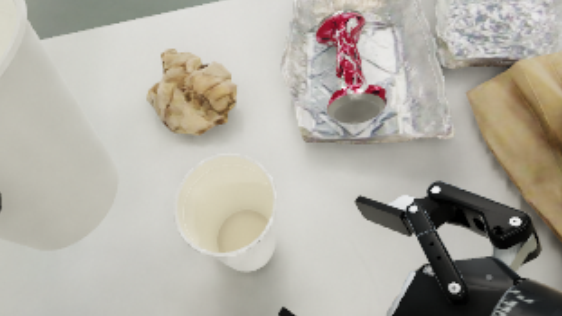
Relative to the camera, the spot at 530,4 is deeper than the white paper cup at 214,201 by 0.107 m.
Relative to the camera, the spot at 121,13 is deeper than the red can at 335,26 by 1.213 m.
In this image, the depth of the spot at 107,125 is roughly 0.478 m.
